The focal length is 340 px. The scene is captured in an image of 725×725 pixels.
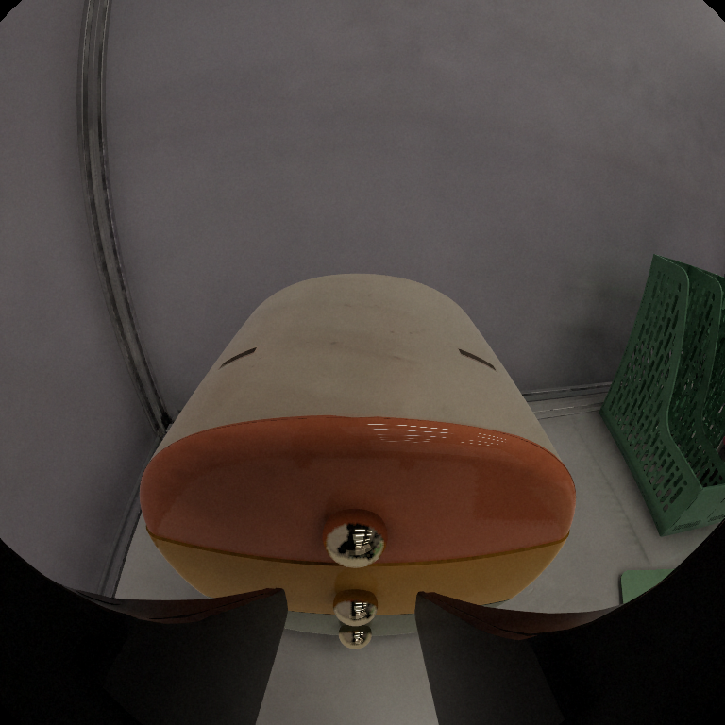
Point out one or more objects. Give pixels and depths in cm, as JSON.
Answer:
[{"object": "green file rack", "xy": [661, 320], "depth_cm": 33.5}, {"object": "white storage box", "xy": [355, 429], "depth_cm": 10.0}]

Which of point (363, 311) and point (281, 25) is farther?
point (281, 25)

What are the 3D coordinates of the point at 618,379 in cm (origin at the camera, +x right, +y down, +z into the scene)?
(40.5, 2.8, 43.7)

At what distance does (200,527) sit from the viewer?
12.6cm

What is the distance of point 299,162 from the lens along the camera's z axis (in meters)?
0.347

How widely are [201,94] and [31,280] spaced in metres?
0.280

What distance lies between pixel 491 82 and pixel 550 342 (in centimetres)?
40.7

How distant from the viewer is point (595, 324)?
1.651 feet

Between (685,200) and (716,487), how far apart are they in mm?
507

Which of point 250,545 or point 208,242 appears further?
point 208,242

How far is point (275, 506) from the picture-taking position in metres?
0.114

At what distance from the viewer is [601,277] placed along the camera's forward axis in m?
0.456

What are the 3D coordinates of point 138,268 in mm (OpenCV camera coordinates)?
(-305, -128, 386)

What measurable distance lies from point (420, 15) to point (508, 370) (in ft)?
1.763

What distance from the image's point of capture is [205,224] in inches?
14.60

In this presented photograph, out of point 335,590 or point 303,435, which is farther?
point 335,590

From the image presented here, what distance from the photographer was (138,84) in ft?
0.840

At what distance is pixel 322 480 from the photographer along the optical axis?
0.106 m
